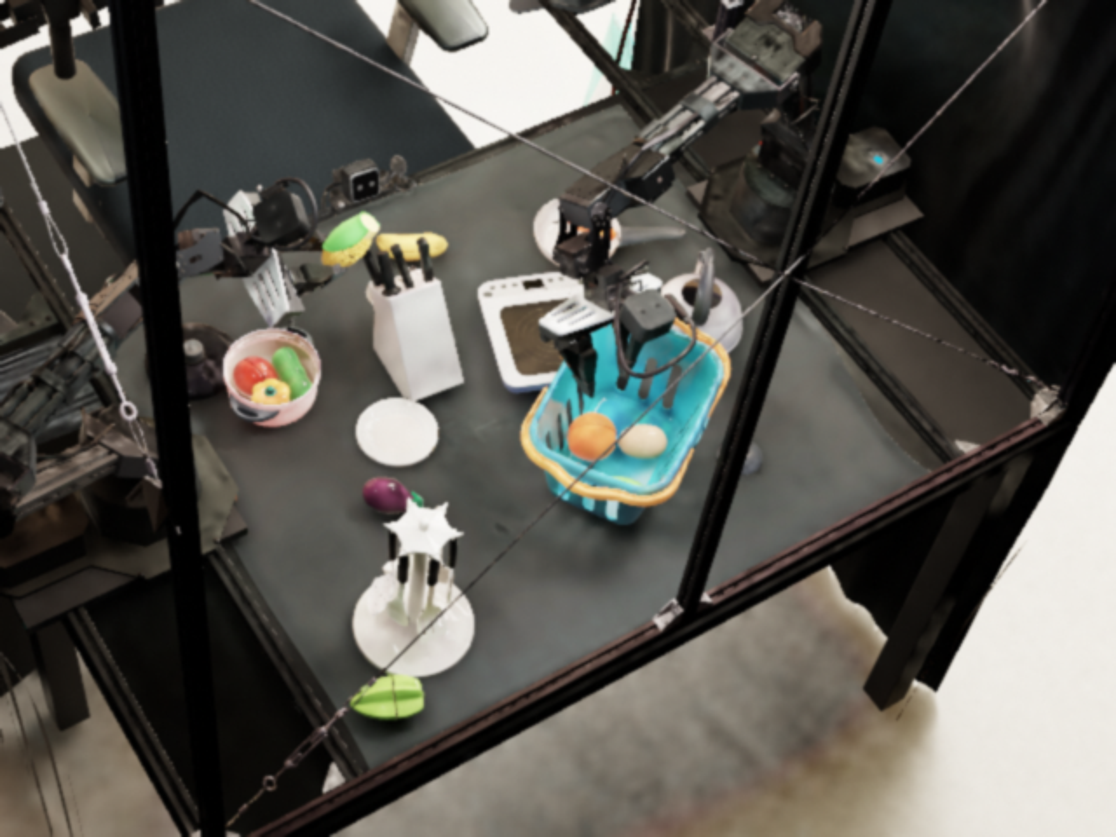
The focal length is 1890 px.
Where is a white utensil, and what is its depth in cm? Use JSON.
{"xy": [379, 597], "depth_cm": 211.8}
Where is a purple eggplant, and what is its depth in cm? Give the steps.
Position in the image: (394, 496)
Edges: (362, 496), (420, 496)
Apparent size = 420 - 362 = 58 px
True size: about 6.8 cm
Depth = focal length * true size / apparent size = 1890 * 6.8 / 58 = 221.6 cm
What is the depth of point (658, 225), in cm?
255.8
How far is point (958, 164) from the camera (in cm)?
245.2
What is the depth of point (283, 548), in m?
2.202
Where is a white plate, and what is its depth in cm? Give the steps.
Position in the image: (414, 433)
Edges: (355, 431), (438, 431)
Apparent size = 438 - 355 = 83 px
True size: about 10.1 cm
Depth = focal length * true size / apparent size = 1890 * 10.1 / 83 = 230.0 cm
